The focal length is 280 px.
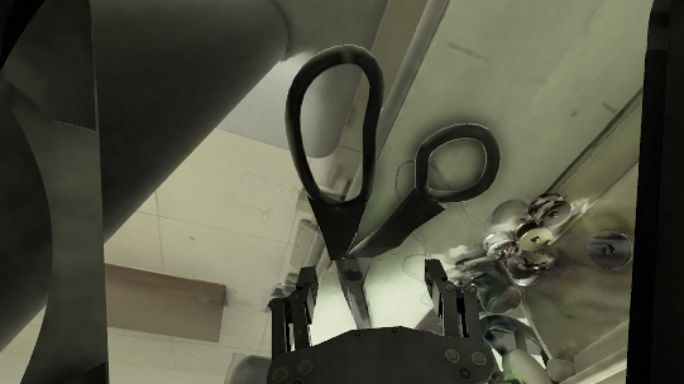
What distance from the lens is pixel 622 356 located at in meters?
0.107

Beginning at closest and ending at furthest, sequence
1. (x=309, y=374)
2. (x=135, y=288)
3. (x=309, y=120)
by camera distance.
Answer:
(x=309, y=374), (x=309, y=120), (x=135, y=288)

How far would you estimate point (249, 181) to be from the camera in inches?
43.35

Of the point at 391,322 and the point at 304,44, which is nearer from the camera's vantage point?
the point at 391,322

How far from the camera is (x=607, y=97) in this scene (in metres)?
0.127

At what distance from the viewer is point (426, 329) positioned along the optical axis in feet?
0.779

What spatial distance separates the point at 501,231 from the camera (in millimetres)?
176

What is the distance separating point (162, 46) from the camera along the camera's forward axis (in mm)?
210

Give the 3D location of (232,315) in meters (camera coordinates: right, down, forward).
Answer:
(-0.614, 0.716, 1.629)

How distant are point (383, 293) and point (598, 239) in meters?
0.144

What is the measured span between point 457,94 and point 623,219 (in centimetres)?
12.3

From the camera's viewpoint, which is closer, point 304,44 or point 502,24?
point 502,24

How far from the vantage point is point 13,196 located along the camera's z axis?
0.357ft

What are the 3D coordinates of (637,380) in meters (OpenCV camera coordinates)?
(0.020, 0.013, 0.017)

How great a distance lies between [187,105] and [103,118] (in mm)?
75

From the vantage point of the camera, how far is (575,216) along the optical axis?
16.8 centimetres

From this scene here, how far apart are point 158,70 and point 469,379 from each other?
0.798 ft
